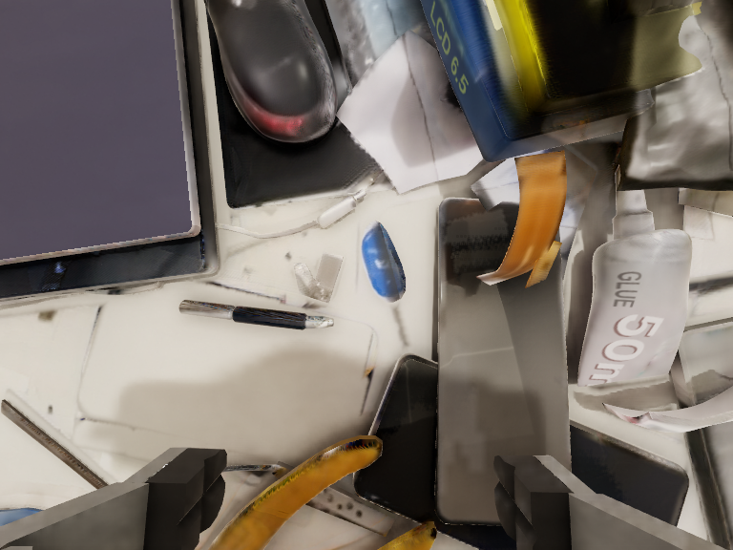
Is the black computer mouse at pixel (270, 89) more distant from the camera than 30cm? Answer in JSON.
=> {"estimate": false}
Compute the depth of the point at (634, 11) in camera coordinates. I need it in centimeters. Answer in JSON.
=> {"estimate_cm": 8.6}
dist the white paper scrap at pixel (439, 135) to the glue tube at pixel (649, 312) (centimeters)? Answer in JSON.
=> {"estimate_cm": 12.8}
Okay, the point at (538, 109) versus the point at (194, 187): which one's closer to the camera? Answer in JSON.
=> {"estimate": "point at (538, 109)"}
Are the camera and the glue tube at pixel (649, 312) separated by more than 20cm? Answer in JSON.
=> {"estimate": false}
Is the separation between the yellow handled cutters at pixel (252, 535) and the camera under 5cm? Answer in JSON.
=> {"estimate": false}
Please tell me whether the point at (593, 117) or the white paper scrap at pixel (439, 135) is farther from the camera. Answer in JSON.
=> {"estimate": "white paper scrap at pixel (439, 135)"}
